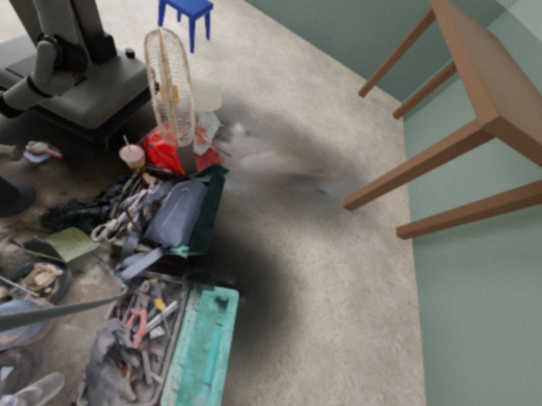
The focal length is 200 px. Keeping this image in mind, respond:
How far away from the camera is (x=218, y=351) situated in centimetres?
72.3

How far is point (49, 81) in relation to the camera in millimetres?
509

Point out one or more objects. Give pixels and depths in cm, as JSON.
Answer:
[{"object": "blue-grey shoulder bag", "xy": [167, 232], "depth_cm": 66.0}, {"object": "tool tray", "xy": [205, 364], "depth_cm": 70.6}, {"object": "grey rag", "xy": [113, 386], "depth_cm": 54.0}]

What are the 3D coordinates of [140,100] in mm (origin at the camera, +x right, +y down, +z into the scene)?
(-680, -524, 968)

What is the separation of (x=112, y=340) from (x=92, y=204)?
0.500 metres

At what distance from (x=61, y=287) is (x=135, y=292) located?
0.222 metres

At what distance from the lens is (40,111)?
29.95 inches

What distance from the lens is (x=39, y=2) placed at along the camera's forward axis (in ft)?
1.438

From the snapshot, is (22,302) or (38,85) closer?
(22,302)

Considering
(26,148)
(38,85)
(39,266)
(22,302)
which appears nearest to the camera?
(22,302)

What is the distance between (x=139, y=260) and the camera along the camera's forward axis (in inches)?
24.75

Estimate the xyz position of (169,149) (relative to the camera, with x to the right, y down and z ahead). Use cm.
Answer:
(-41.6, -21.8, 77.2)

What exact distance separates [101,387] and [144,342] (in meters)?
0.129

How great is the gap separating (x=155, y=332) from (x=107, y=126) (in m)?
0.871

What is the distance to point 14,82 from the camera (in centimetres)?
68.5

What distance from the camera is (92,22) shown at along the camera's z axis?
0.758 metres

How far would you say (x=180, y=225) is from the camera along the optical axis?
67.5 cm

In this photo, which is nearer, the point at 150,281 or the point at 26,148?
the point at 150,281
